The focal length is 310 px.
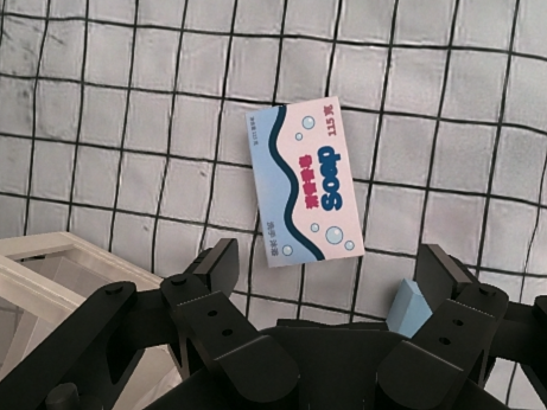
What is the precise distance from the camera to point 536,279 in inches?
7.79

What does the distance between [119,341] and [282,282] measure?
13.6 centimetres

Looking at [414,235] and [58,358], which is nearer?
[58,358]

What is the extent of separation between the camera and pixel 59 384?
71 millimetres

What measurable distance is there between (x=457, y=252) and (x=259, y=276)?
13.9 centimetres

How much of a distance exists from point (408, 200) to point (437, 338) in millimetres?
152

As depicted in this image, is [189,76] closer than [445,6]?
No

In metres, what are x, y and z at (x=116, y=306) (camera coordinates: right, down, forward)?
(-0.044, 0.029, 0.096)

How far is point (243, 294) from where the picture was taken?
0.776 ft

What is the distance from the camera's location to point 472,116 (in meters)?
0.192

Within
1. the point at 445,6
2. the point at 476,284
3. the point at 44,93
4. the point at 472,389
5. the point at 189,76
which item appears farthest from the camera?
the point at 44,93

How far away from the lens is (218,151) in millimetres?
238

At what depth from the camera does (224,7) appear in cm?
23.2

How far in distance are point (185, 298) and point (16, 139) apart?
0.265 m

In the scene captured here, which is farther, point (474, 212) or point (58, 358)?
point (474, 212)

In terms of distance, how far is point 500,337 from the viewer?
89 millimetres

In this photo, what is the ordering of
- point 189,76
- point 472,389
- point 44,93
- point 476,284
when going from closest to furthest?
point 472,389, point 476,284, point 189,76, point 44,93

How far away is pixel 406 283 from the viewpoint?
0.640 ft

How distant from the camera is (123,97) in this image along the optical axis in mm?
255

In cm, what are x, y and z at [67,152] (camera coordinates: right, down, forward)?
(-16.1, -4.2, 26.7)

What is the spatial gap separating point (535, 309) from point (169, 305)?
110 millimetres

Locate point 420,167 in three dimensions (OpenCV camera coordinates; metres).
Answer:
(0.102, -0.026, 0.201)

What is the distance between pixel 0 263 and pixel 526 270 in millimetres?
327
